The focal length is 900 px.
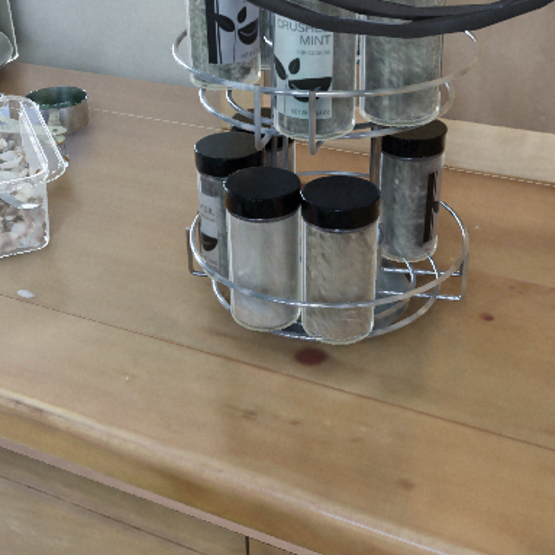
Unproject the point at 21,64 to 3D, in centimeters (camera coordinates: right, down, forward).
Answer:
(-29.7, -24.7, 102.1)

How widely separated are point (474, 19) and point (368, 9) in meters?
0.03

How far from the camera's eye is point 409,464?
46.8 cm

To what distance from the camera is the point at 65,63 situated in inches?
40.73

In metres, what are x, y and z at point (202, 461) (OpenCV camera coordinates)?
(-0.040, 0.096, 0.473)

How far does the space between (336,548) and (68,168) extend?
0.45 metres

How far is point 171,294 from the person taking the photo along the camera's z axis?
23.84 inches

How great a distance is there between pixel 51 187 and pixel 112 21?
30.9cm

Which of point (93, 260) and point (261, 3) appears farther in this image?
point (93, 260)

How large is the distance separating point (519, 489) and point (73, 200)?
431 mm

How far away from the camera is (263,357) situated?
546 millimetres

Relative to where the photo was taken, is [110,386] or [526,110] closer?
[110,386]

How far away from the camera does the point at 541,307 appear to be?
58.5 cm

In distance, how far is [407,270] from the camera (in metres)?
0.60

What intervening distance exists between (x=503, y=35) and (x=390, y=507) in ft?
1.35

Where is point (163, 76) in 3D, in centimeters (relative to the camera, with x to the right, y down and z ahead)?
(-12.7, -22.4, 98.5)

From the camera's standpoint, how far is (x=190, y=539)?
59.4 cm

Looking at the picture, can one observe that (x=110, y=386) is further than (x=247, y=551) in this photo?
No

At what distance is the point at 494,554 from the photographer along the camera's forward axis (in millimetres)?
419

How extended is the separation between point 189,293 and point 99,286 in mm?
64

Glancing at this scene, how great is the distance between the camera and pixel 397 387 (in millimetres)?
519

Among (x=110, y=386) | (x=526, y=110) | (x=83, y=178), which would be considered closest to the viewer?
(x=110, y=386)

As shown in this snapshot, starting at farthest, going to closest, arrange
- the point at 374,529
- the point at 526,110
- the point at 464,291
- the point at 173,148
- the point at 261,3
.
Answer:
the point at 173,148 > the point at 526,110 > the point at 464,291 > the point at 374,529 > the point at 261,3
